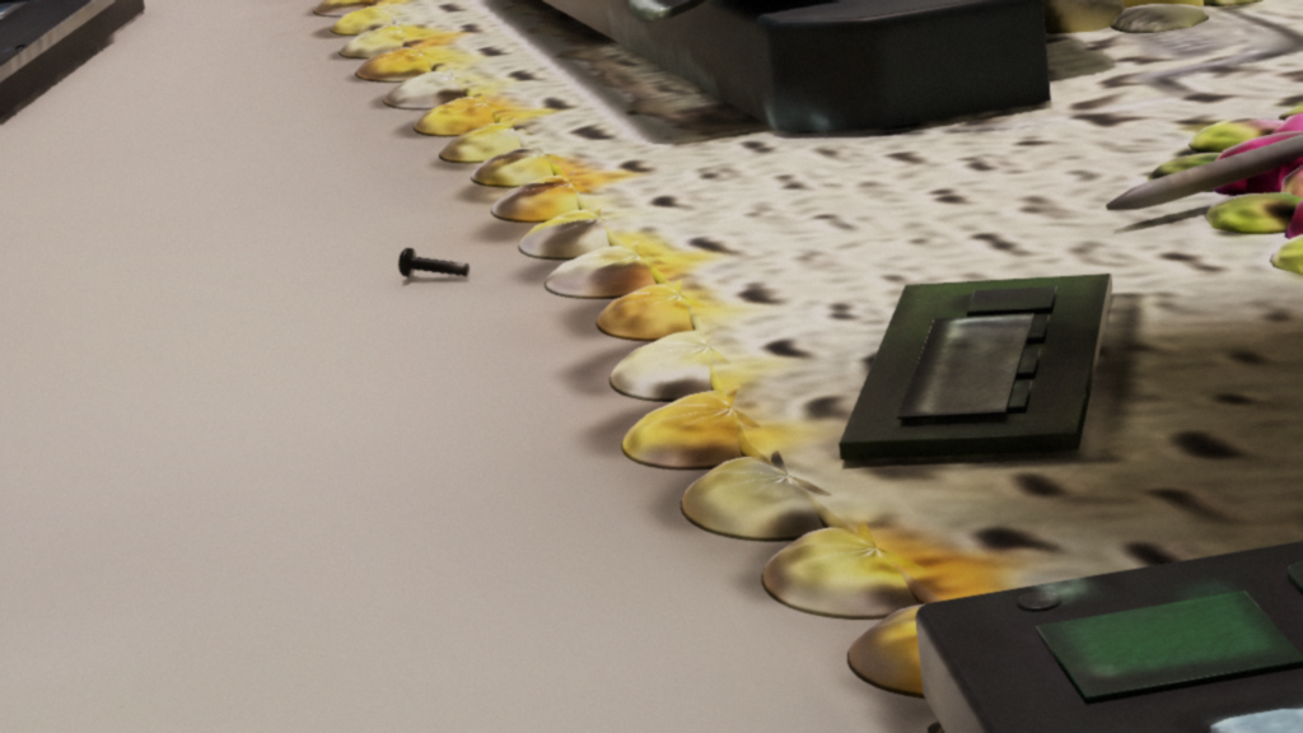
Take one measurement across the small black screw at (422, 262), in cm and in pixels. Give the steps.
Actual span ~ 1.1 cm
Edges: (398, 262), (461, 262)
Apparent span = 461 - 398 = 63 px
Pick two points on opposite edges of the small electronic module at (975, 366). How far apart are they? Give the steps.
Actual span ~ 3.1 cm
Edges: (869, 371), (1096, 361)
Apparent span = sqrt((1096 - 869)**2 + (371 - 361)**2) = 227 px
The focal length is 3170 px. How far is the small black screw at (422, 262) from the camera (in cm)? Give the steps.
Distance from the camera = focal length * actual span / apparent span = 3170 * 1.1 / 63 = 55.3 cm
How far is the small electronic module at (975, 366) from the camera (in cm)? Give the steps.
Distance from the camera = focal length * actual span / apparent span = 3170 * 3.1 / 227 = 43.3 cm
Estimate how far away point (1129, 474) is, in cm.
39.0
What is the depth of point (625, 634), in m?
0.367
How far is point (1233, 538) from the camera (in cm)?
36.5
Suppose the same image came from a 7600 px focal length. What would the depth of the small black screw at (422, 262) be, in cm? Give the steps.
Distance from the camera = focal length * actual span / apparent span = 7600 * 1.1 / 63 = 132.7 cm
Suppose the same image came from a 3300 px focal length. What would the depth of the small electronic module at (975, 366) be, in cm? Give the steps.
Distance from the camera = focal length * actual span / apparent span = 3300 * 3.1 / 227 = 45.1 cm
